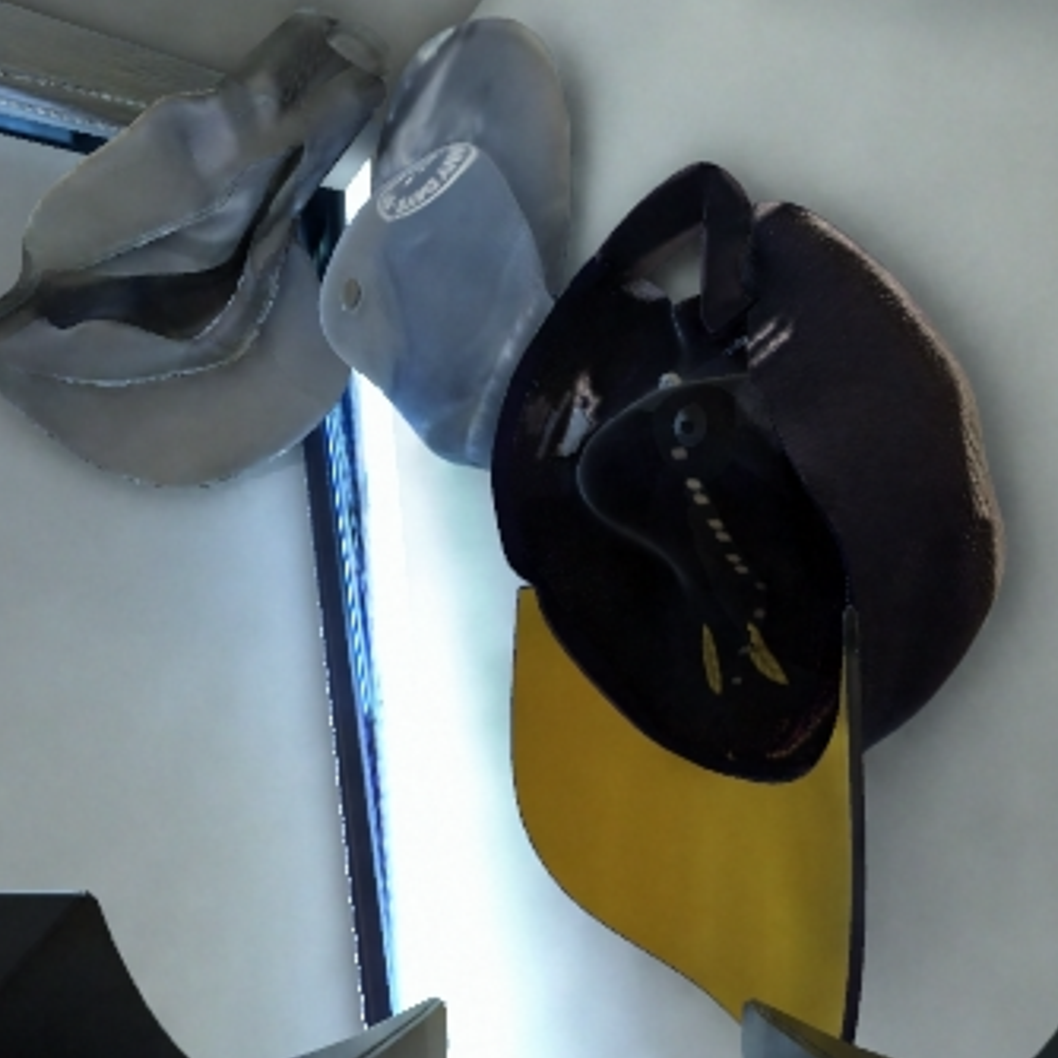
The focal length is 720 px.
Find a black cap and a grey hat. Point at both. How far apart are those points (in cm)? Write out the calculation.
Black cap: pixel (692, 530), depth ≈ 23.8 cm
Grey hat: pixel (201, 197), depth ≈ 36.0 cm
Gap across the image ≈ 27.5 cm
Depth gap = 36.0 - 23.8 = 12.2 cm
Total distance = √(gap across the image² + depth gap²) = √(27.5² + 12.2²) = 30.1 cm
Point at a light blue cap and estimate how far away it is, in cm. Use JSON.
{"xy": [483, 194], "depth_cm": 30.8}
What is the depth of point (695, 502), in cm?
22.9
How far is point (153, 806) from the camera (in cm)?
36.9
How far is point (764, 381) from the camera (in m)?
0.212
